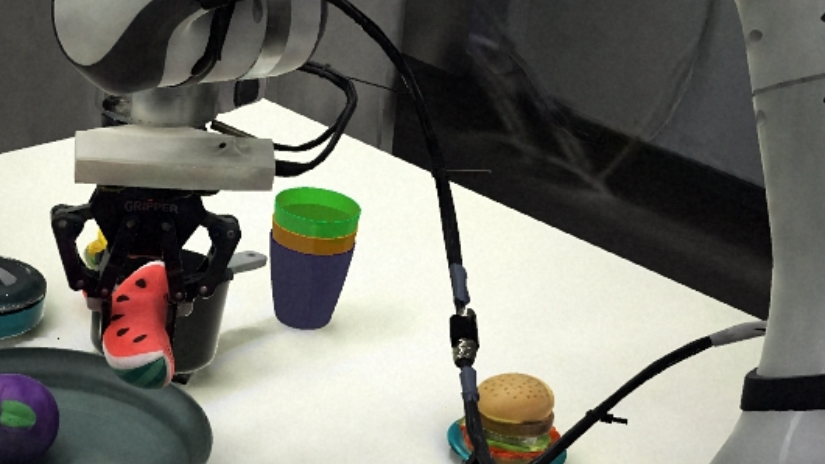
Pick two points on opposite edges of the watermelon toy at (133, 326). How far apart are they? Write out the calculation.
Actual size ~ 4.3 cm
Edges: (106, 329), (164, 324)
Apparent size = sqrt((164 - 106)**2 + (329 - 324)**2) = 58 px
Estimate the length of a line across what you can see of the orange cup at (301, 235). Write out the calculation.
Actual size ~ 7.2 cm
Edges: (272, 231), (353, 243)
Apparent size = sqrt((353 - 272)**2 + (243 - 231)**2) = 82 px
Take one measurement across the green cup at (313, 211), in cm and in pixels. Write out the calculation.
Actual size ~ 7.6 cm
Edges: (274, 205), (359, 219)
Apparent size = sqrt((359 - 274)**2 + (219 - 205)**2) = 86 px
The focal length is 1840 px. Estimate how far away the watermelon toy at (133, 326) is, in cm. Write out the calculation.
Distance = focal length * actual size / apparent size = 1840 * 4.3 / 58 = 136.4 cm
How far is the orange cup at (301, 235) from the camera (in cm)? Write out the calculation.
Distance = focal length * actual size / apparent size = 1840 * 7.2 / 82 = 161.6 cm
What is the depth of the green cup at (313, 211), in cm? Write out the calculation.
Distance = focal length * actual size / apparent size = 1840 * 7.6 / 86 = 162.6 cm
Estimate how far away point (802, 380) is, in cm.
77.4
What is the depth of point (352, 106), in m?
1.309
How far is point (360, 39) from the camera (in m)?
3.172
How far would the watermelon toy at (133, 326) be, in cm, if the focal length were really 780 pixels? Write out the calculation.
Distance = focal length * actual size / apparent size = 780 * 4.3 / 58 = 57.8 cm
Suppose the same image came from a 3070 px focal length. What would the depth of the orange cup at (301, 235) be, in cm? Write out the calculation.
Distance = focal length * actual size / apparent size = 3070 * 7.2 / 82 = 269.6 cm
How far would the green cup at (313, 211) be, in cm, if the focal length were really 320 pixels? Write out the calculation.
Distance = focal length * actual size / apparent size = 320 * 7.6 / 86 = 28.3 cm
